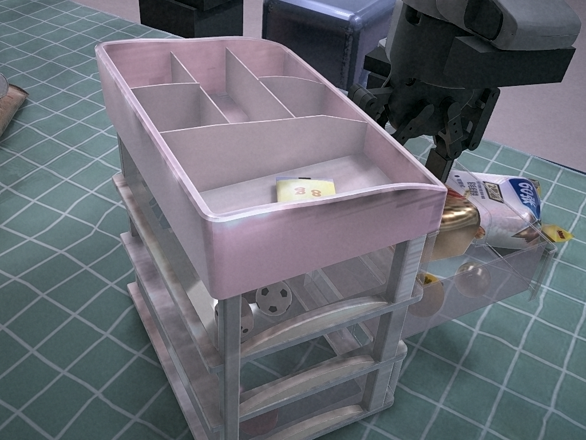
Q1. What's the depth to pixel [415, 350]?
A1. 22.3 in

Q2. the depth at pixel [131, 85]?
A2. 18.8 in

Q3. depth of pixel [16, 129]
A3. 31.3 in

Q4. I'd like the distance from the camera to pixel [522, 364].
A4. 22.1 in

Q5. I need to know which of pixel [18, 357] and pixel [217, 246] is farther from the camera.
A5. Pixel [18, 357]

Q6. Can you tell how far pixel [303, 392] is from the camera?
A6. 17.5 in

Q7. Can you measure pixel [131, 85] to pixel [522, 364]?
A7. 15.9 in

